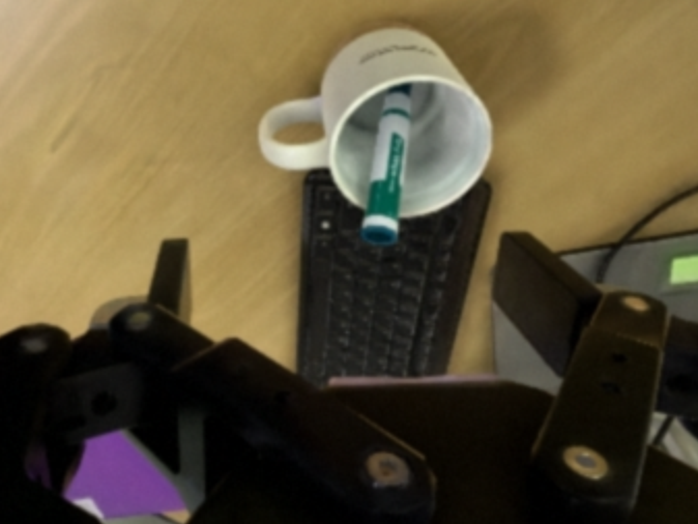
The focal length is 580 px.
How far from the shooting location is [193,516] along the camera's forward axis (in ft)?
0.253

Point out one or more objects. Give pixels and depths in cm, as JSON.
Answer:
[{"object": "marker", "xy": [390, 129], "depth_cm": 34.7}, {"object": "white mug", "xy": [365, 69], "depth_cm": 32.0}]

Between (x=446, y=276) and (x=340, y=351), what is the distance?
124mm

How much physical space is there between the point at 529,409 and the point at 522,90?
14.74 inches

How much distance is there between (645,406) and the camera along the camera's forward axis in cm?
9.4

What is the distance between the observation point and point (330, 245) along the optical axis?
1.566 feet

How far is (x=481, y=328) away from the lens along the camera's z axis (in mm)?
584

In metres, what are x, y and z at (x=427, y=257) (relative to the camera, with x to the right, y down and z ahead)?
(0.059, -0.006, 0.489)

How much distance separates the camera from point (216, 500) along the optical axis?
3.08 inches

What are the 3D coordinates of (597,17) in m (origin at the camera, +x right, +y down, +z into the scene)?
(0.161, -0.166, 0.405)

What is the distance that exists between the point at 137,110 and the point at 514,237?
33.0 centimetres

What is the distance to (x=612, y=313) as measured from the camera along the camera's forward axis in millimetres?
125

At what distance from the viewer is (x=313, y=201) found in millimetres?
453

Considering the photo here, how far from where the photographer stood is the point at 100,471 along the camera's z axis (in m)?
0.664

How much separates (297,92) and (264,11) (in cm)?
6.3
